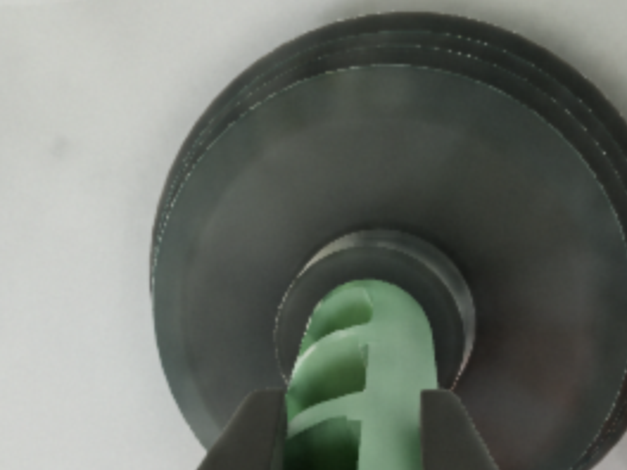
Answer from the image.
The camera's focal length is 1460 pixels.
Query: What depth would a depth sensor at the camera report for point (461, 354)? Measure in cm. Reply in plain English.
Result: From the lens, point (461, 354) is about 20.1 cm away.
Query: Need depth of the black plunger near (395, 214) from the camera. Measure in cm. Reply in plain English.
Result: The black plunger near (395, 214) sits 21.8 cm from the camera.
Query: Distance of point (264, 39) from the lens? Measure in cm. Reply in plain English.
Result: As far as I can tell, point (264, 39) is 27.2 cm from the camera.
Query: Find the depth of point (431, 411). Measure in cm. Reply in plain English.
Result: The camera is separated from point (431, 411) by 12.5 cm.
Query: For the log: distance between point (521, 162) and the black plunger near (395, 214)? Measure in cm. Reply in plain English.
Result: The distance of point (521, 162) from the black plunger near (395, 214) is about 2.0 cm.
